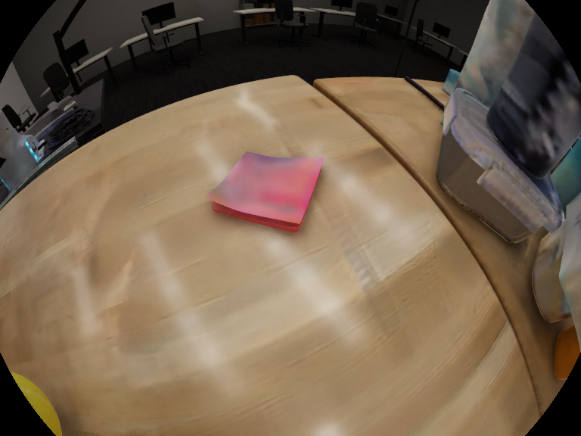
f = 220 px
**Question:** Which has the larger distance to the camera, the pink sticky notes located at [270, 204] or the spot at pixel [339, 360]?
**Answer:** The pink sticky notes located at [270, 204]

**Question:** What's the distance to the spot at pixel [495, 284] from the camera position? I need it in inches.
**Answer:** 5.0 inches

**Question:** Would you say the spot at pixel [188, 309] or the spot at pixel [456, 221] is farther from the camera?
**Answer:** The spot at pixel [456, 221]

